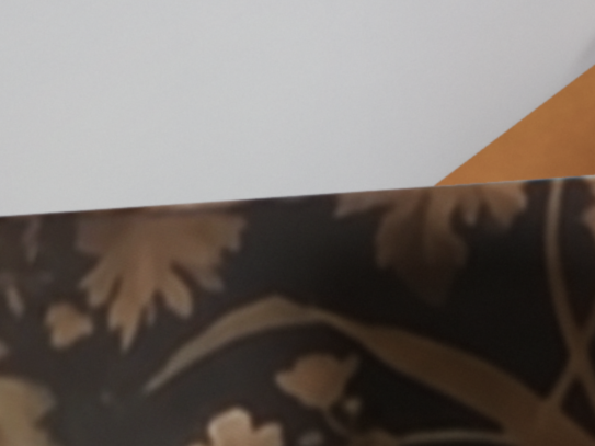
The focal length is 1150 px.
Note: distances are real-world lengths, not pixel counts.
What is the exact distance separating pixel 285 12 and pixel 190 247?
0.214 m

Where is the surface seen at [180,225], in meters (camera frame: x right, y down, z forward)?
(-0.036, 0.001, 0.348)

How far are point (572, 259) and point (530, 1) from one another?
350mm

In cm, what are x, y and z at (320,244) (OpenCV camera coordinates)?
(0.7, 0.6, 33.3)

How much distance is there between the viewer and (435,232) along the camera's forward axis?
32.8 cm

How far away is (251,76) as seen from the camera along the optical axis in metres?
0.542

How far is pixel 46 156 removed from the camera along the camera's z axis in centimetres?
49.9

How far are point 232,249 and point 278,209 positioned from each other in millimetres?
19

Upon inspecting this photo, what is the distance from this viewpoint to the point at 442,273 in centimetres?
32.0

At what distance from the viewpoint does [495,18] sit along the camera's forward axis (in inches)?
24.62

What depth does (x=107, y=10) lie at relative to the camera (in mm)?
467

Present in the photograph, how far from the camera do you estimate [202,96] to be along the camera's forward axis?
532 millimetres

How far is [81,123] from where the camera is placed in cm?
49.8

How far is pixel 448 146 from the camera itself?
681 mm

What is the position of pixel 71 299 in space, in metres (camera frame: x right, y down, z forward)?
(-0.067, 0.023, 0.338)
